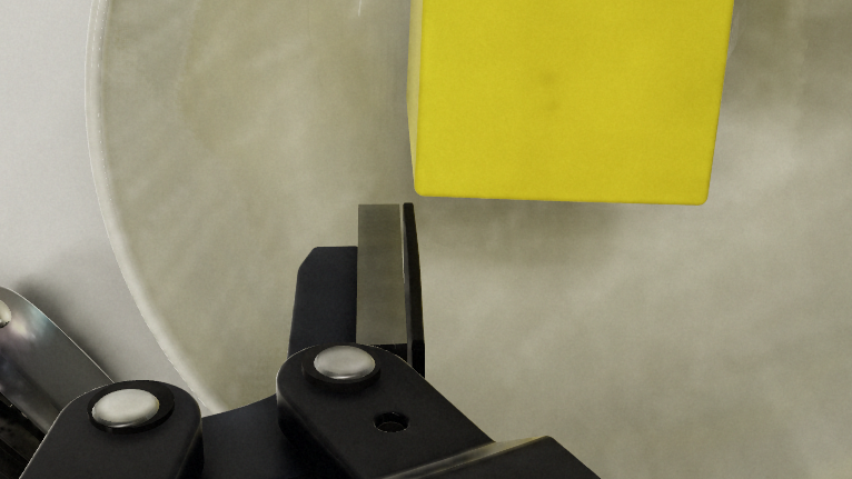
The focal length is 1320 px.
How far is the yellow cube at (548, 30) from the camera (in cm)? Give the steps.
True size ≈ 5.2 cm
Opposite edges: (409, 24), (729, 39)
Size in the image = √((729 − 409)² + (39 − 24)²) = 320 px
Distance from the camera = focal length × true size / size in the image = 1320 × 5.2 / 320 = 21.4 cm
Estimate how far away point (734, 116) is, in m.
0.262
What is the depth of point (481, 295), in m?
0.257
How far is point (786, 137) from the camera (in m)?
0.254
